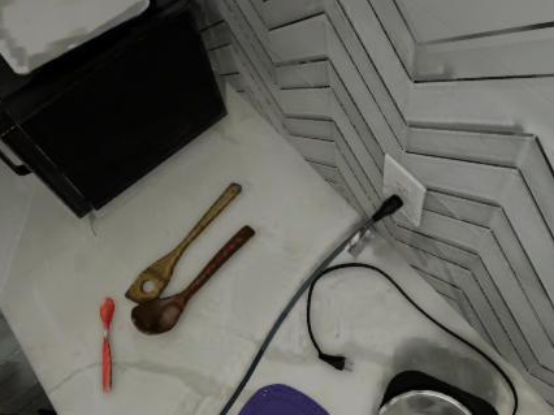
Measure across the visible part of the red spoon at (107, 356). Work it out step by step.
True size ≈ 16.9 cm
Opposite edges: (107, 297), (107, 392)
Size in the image = 392 - 297 = 95 px
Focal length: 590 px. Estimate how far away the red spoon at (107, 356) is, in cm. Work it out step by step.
Depth = focal length · true size / size in the image = 590 · 16.9 / 95 = 105.0 cm
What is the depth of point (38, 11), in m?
0.97
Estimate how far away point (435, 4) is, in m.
0.53
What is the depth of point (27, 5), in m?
0.98
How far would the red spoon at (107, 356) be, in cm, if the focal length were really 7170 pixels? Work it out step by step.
Depth = focal length · true size / size in the image = 7170 · 16.9 / 95 = 1275.5 cm
